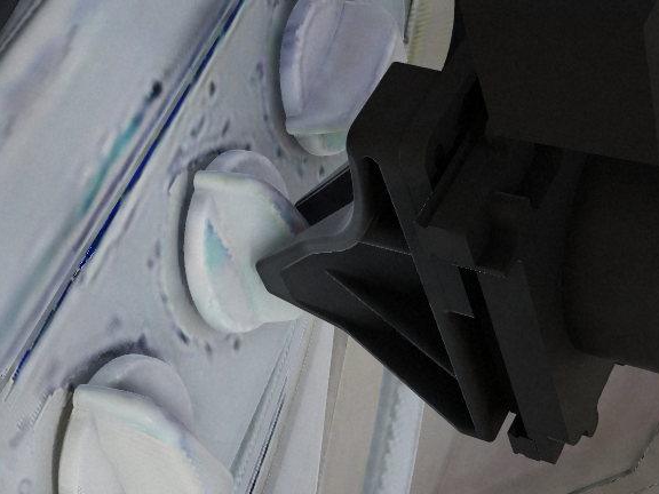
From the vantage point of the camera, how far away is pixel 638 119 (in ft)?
0.54

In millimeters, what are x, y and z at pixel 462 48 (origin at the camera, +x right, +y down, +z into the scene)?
(24, -36, 230)

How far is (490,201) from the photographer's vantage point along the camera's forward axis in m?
0.22

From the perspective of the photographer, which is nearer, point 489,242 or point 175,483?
point 489,242

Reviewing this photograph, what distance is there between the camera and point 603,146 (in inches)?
6.83

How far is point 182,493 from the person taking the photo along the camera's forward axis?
0.974ft

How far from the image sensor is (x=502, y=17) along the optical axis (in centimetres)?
16.3

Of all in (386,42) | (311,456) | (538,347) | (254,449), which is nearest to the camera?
(538,347)

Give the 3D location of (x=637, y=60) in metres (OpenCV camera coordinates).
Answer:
(0.038, -0.023, 0.157)

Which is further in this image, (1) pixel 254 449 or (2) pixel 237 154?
(1) pixel 254 449

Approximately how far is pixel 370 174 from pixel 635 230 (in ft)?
0.16

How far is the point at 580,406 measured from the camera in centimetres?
26.6

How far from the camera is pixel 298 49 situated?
0.37 m

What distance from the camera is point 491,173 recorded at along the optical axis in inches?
8.62

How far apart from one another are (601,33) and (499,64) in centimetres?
1.8

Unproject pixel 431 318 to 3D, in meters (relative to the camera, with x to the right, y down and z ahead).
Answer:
(0.023, 0.016, 0.290)

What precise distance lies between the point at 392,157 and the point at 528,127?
4.7 cm

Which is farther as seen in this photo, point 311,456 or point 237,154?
point 311,456

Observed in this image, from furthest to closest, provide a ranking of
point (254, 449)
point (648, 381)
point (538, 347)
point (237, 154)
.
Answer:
point (648, 381)
point (254, 449)
point (237, 154)
point (538, 347)

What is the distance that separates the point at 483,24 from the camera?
16.6cm

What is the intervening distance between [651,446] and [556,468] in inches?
3.88

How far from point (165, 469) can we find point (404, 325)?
0.07 m

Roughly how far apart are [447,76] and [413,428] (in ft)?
0.70
